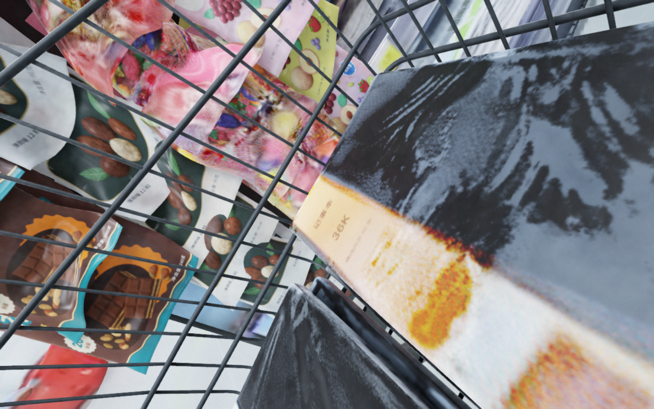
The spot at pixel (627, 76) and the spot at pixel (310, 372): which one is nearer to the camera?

The spot at pixel (627, 76)

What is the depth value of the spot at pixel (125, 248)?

331 mm

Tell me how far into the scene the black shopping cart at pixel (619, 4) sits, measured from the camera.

133 mm

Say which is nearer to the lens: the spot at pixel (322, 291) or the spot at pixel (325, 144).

The spot at pixel (322, 291)

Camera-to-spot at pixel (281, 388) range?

188 mm

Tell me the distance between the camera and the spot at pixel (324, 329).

179 mm

